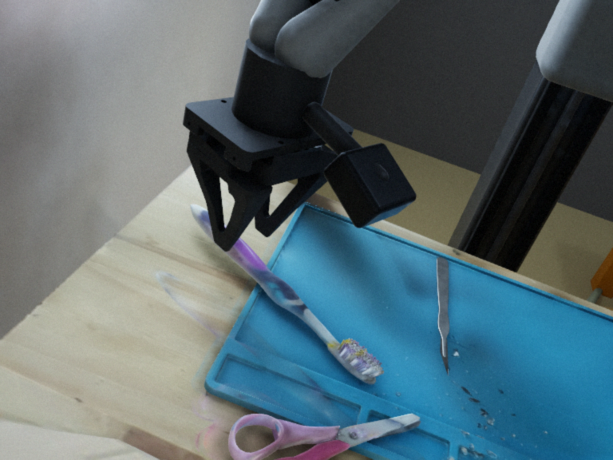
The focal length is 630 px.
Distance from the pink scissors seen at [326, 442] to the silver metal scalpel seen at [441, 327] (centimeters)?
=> 15.8 cm.
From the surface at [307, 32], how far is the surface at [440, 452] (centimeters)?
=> 26.1 cm.
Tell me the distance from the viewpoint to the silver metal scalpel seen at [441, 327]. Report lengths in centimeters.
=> 47.5 cm.
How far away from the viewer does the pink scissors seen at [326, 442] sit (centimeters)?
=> 35.5 cm.
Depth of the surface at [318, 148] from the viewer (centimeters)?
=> 41.6 cm.
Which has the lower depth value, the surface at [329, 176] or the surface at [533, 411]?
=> The surface at [329, 176].
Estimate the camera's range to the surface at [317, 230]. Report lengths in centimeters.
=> 54.5 cm.
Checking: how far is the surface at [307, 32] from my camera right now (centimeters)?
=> 36.2 cm.
